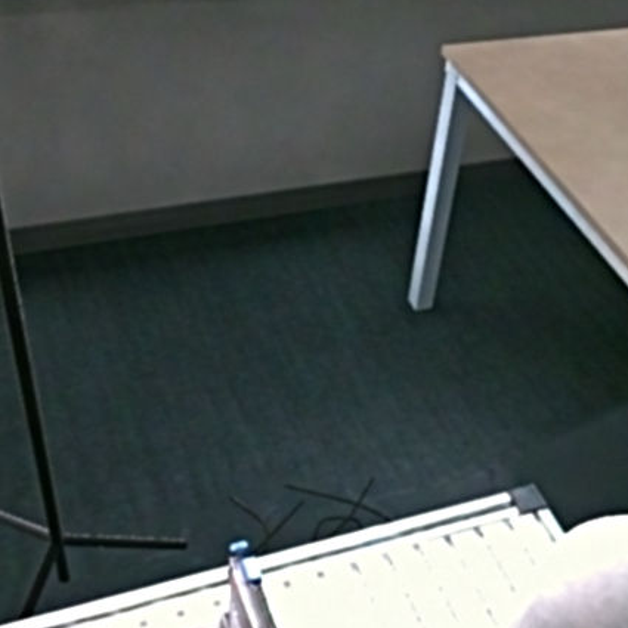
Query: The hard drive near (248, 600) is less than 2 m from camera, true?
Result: yes
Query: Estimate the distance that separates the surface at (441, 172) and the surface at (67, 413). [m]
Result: Straight line: 1.08 m.
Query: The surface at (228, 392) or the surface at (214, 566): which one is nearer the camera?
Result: The surface at (214, 566) is closer to the camera.
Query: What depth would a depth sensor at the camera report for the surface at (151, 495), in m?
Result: Roughly 2.20 m from the viewpoint.
